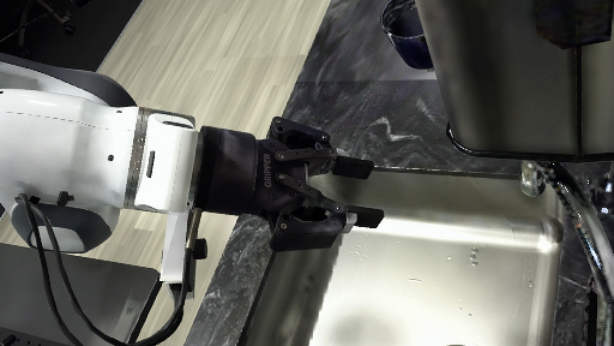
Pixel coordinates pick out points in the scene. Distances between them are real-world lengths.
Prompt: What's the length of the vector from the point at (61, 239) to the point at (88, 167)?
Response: 97 millimeters.

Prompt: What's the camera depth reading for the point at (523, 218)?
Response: 870 millimeters.

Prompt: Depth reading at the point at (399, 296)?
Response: 904 millimeters.

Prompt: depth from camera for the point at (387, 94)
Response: 965 millimeters.

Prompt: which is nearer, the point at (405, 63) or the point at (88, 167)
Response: The point at (88, 167).

